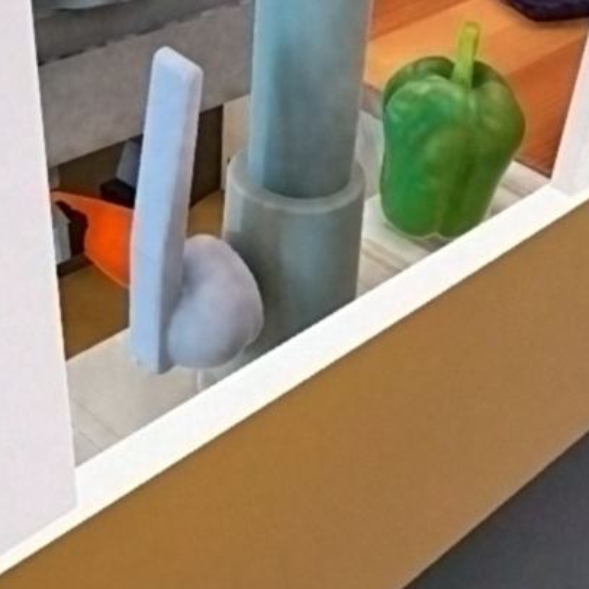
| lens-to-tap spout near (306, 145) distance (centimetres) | 27 |
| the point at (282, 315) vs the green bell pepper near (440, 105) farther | green bell pepper near (440, 105) |
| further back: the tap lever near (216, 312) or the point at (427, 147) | point at (427, 147) |
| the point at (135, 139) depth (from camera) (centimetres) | 45 |
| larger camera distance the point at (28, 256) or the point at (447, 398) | point at (447, 398) |
